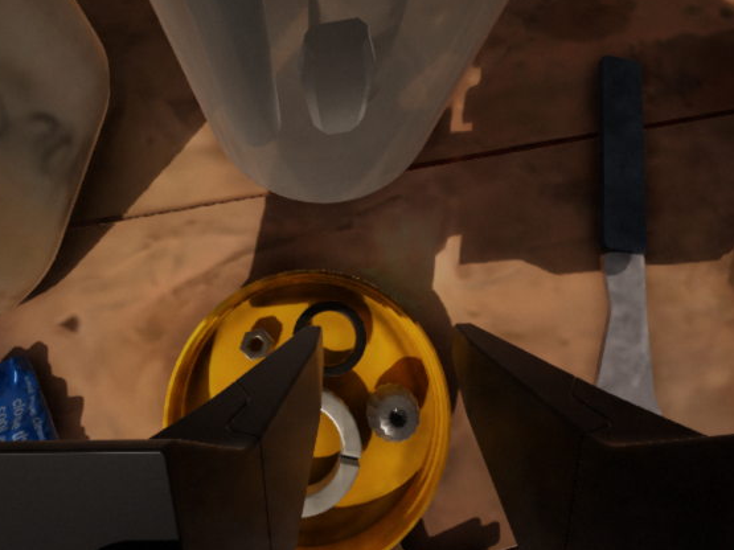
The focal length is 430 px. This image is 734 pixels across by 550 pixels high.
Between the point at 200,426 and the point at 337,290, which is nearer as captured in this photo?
the point at 200,426

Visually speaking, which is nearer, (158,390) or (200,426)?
(200,426)

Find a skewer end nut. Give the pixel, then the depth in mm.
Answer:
(388, 411), 143 mm

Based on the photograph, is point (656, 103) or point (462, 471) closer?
point (462, 471)

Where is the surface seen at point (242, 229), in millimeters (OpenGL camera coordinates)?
(-48, 18, -163)

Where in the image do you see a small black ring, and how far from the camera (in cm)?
(360,341), 15.3 cm

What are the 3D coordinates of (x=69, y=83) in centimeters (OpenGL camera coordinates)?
(-9.5, 6.1, -12.6)

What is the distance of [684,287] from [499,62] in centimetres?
12.0

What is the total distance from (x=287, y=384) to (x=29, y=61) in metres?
0.115

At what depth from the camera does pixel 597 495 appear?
0.059 meters

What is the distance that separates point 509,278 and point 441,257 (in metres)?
0.028

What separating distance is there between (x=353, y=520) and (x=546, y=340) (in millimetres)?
95

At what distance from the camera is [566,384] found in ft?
0.245

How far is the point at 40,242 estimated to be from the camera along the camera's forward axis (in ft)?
0.433

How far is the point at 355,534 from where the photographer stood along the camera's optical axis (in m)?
0.151

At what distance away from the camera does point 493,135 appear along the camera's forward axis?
0.182m

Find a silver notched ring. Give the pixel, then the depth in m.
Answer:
[349, 432], 0.145 m

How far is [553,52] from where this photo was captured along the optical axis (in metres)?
0.192

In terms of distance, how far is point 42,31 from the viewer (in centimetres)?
10.9

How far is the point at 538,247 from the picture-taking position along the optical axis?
17.7cm
